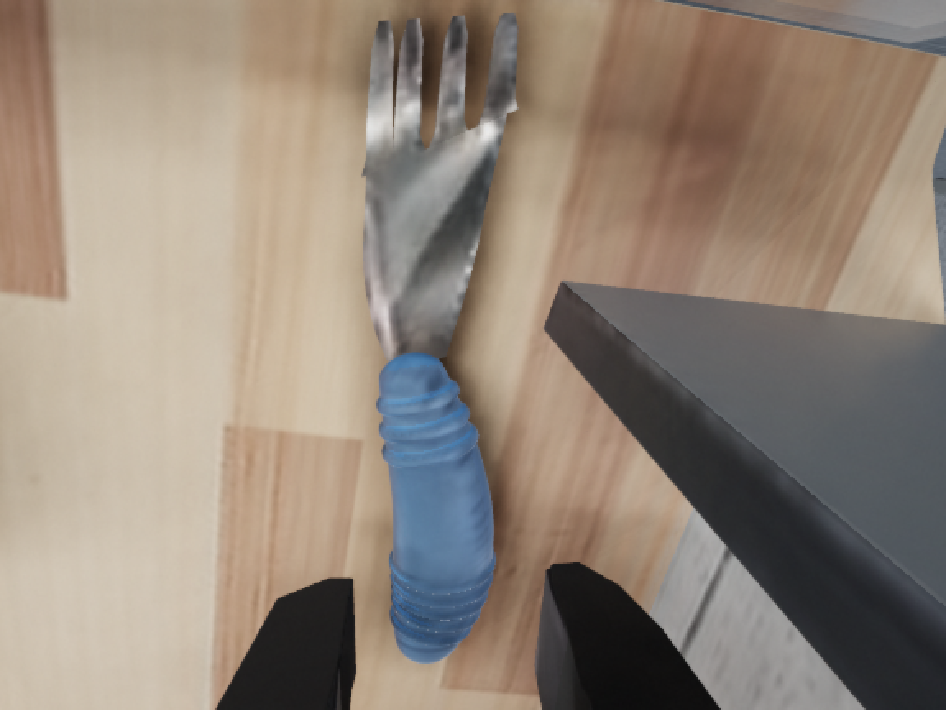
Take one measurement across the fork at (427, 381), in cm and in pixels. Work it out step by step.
Real size ~ 12.7 cm
Opposite edges: (413, 661), (445, 34)
Size in the image = sqrt((445 - 413)**2 + (661 - 34)**2) = 628 px
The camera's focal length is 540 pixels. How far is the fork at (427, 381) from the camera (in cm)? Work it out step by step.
Distance from the camera = focal length * real size / size in the image = 540 * 12.7 / 628 = 10.9 cm
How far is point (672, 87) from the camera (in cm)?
9.7
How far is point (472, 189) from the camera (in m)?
0.10
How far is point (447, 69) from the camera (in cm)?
9.1
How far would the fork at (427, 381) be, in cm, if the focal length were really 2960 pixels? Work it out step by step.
Distance from the camera = focal length * real size / size in the image = 2960 * 12.7 / 628 = 59.9 cm
